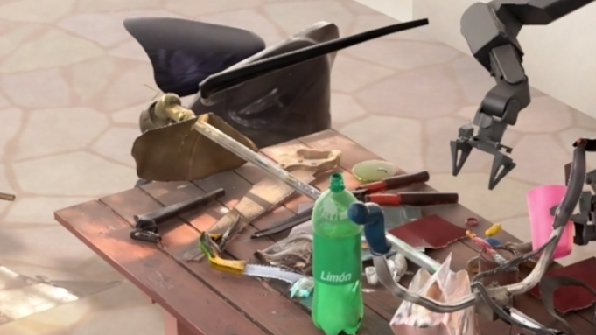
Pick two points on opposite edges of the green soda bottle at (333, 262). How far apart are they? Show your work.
Real size ~ 9.8 cm
Edges: (312, 262), (362, 262)
Apparent size = 362 - 312 = 50 px
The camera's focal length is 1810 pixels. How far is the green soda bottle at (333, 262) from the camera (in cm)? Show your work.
Distance from the camera = focal length * real size / apparent size = 1810 * 9.8 / 50 = 354.8 cm
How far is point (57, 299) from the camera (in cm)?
542.1
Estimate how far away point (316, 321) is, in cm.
361.9
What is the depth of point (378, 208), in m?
3.207
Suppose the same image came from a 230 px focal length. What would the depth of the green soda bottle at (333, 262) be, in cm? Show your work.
Distance from the camera = focal length * real size / apparent size = 230 * 9.8 / 50 = 45.1 cm
